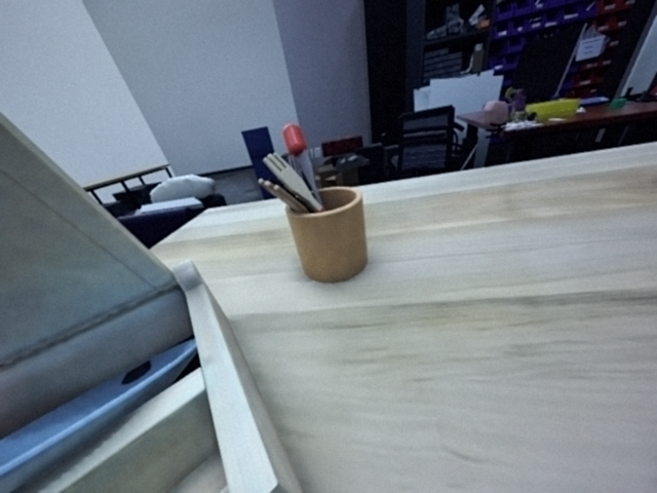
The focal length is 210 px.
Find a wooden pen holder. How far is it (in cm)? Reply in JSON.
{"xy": [318, 245], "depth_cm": 14.4}
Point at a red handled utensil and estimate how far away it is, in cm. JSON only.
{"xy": [297, 144], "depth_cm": 17.6}
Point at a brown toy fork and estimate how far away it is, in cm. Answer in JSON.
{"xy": [278, 190], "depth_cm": 11.8}
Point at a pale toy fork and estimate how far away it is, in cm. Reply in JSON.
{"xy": [293, 178], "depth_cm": 15.3}
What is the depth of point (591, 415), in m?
0.077
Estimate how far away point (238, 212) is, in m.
0.355
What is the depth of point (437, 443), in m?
0.078
